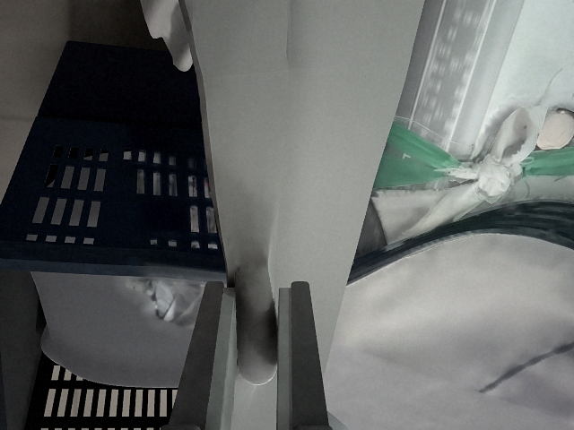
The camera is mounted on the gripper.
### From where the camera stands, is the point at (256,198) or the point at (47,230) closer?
The point at (256,198)

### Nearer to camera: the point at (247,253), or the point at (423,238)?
The point at (247,253)

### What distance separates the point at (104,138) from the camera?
About 80.8 cm

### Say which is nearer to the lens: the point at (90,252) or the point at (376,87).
The point at (376,87)

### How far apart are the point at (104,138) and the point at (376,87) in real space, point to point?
About 64.9 cm

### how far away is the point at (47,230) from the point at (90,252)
About 6.3 cm

